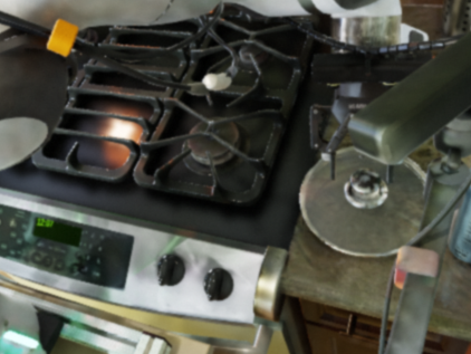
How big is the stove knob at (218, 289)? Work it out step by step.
Real size ≈ 4.9 cm
Opposite edges: (218, 268), (218, 301)
Apparent size = 301 - 268 = 33 px
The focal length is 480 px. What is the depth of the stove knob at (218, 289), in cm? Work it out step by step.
Distance = focal length · real size / apparent size = 480 · 4.9 / 33 = 71.3 cm
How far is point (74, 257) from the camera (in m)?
0.802
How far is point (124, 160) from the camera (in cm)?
87.0
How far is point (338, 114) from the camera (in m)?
0.657
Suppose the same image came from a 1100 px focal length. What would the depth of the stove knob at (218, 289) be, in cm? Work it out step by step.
Distance = focal length · real size / apparent size = 1100 · 4.9 / 33 = 163.3 cm
